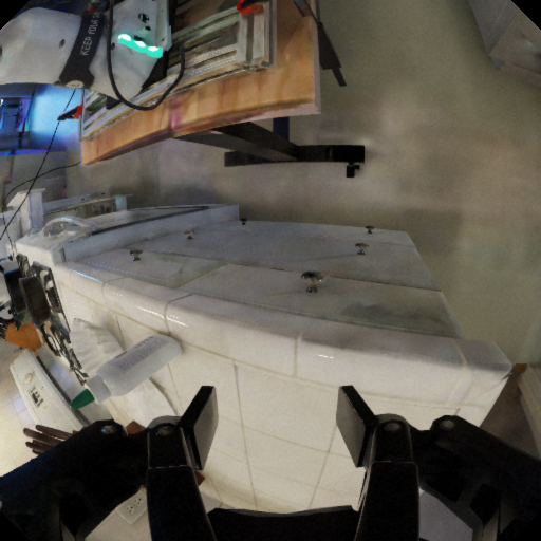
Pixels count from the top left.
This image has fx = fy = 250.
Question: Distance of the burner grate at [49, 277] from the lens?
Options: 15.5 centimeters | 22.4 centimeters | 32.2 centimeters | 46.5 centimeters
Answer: 46.5 centimeters

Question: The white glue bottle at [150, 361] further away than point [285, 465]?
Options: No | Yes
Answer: No

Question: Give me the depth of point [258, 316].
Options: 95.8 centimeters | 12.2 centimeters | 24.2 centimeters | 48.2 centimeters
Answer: 24.2 centimeters

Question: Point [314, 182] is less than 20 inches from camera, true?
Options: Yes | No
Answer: No

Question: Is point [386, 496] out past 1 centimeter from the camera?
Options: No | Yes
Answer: Yes

